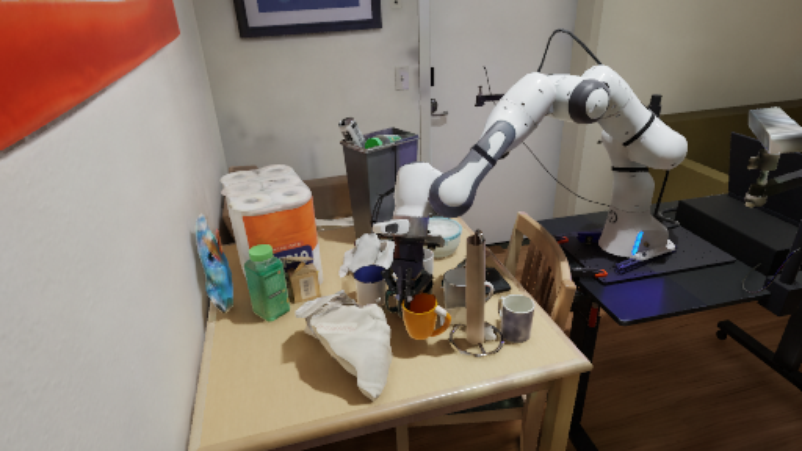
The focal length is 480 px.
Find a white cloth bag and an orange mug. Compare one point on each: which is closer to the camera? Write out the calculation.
White cloth bag: at (332, 324), depth ≈ 106.5 cm
Orange mug: at (423, 309), depth ≈ 118.7 cm
Compare the depths: 106.5 < 118.7
Answer: white cloth bag
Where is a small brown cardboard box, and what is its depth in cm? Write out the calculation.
Location: (303, 282)
Opposite edges: (288, 281), (317, 272)
Size in the image = √((317 - 288)² + (281 - 272)²) = 30 px
True size ≈ 8.3 cm
Depth = focal length × true size / size in the image = 480 × 8.3 / 30 = 132.8 cm
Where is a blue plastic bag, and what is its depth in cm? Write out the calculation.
Location: (215, 271)
Opposite edges: (206, 219), (225, 313)
Size in the image = √((225 - 206)² + (313 - 219)²) = 96 px
True size ≈ 26.1 cm
Depth = focal length × true size / size in the image = 480 × 26.1 / 96 = 130.5 cm
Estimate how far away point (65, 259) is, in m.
0.596
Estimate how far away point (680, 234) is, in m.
1.611
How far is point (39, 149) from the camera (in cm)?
57.5
